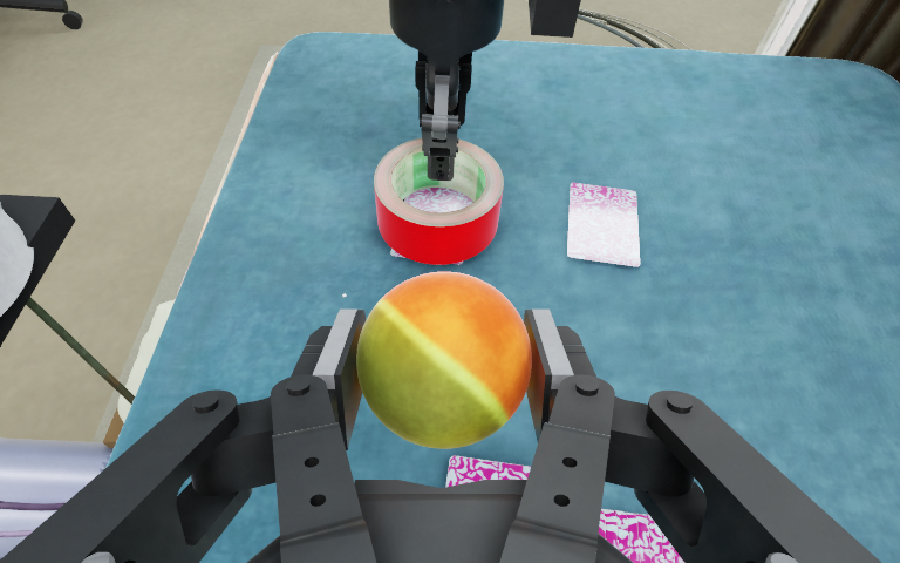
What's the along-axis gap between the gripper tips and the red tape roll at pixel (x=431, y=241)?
0.254 meters
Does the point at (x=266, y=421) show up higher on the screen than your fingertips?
No
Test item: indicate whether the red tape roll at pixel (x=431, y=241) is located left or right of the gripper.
Left
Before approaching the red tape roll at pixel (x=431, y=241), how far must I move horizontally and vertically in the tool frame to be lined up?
0.012 meters to the left / 0.059 meters down
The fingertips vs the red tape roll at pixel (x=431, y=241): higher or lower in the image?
Lower
